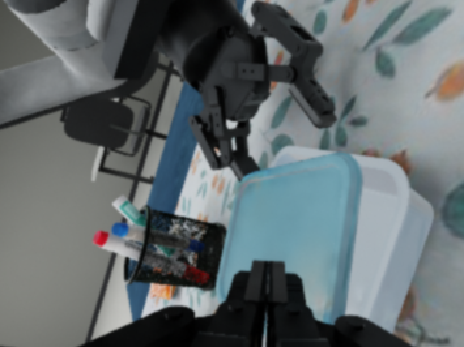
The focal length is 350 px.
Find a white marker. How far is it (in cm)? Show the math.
Pixel: (106, 240)
Edge pixels: (94, 235), (139, 252)
Apparent span = sqrt((139 - 94)^2 + (252 - 235)^2) = 48 px
Actual span ≈ 4.6 cm
Distance = focal length * actual span / apparent span = 350 * 4.6 / 48 = 33.5 cm
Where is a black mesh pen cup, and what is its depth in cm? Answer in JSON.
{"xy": [154, 277], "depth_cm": 38.3}
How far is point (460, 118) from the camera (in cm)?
19.7
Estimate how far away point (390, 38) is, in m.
0.264
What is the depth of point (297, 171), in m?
0.236
